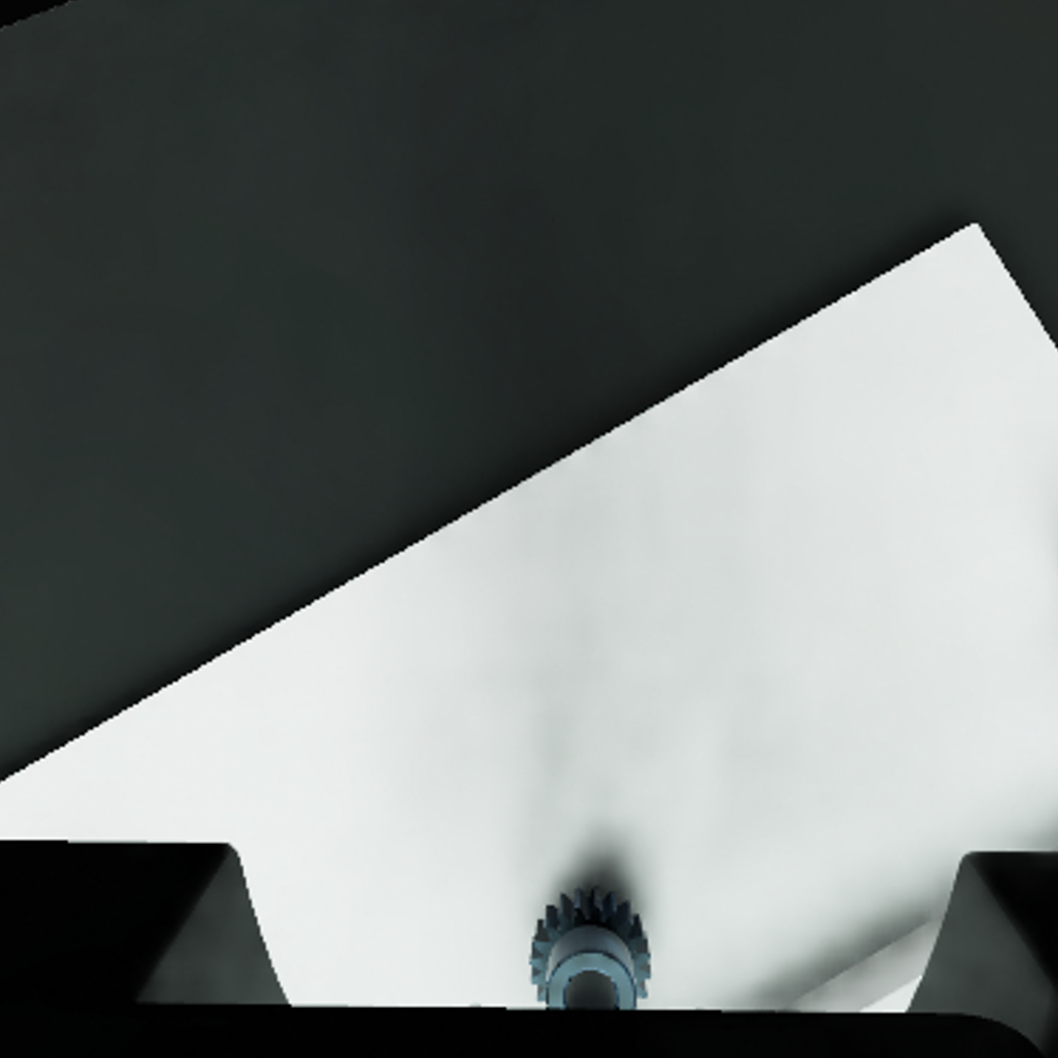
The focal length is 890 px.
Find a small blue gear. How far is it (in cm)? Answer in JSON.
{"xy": [586, 954], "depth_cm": 15.2}
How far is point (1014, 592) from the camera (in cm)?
17.5
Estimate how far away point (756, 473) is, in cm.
17.8
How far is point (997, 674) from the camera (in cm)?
17.4
